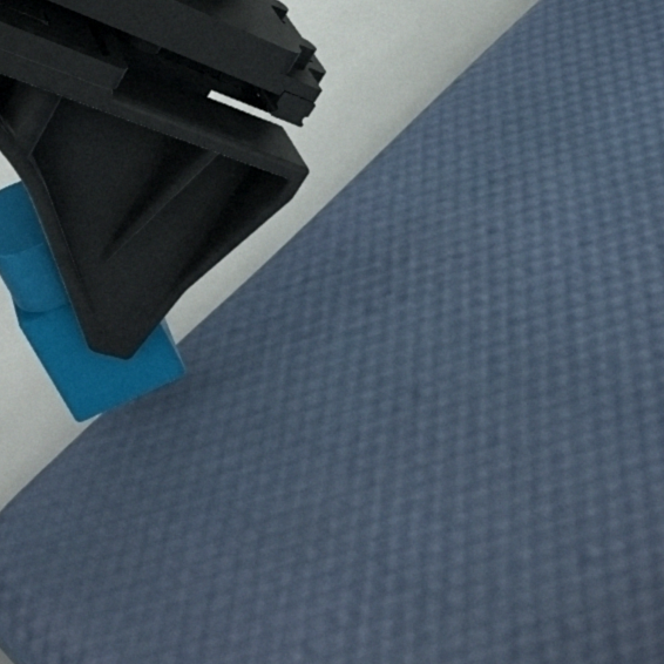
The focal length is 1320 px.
Relative to the camera, the spot at pixel (28, 514) sits at a depth of 0.37 meters.
In the depth comparison of the spot at pixel (498, 268) and the spot at pixel (215, 632), the closer one is the spot at pixel (215, 632).
The range offset of the spot at pixel (632, 284) beyond the spot at pixel (87, 119) is 0.08 meters.
The spot at pixel (288, 305) lies at roughly 0.40 meters from the camera.
Judging by eye, the spot at pixel (524, 94) is 0.44 meters from the camera.
The distance from the spot at pixel (87, 119) to the spot at pixel (524, 94) is 0.19 meters.
